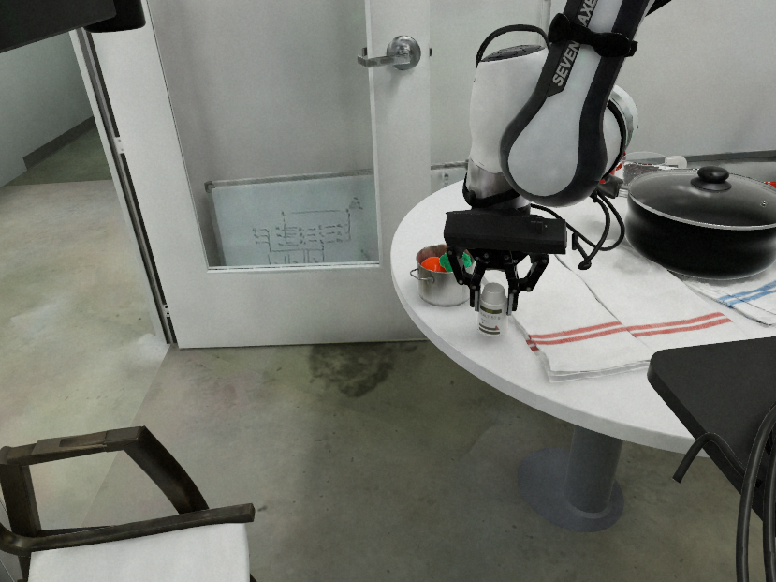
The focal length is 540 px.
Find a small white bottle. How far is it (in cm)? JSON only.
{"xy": [497, 298], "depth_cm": 73.6}
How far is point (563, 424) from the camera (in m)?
1.521
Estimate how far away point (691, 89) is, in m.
1.678
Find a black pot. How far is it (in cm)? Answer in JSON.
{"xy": [659, 236], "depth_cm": 88.4}
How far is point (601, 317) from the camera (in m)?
0.802
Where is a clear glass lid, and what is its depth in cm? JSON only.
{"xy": [745, 196], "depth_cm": 86.2}
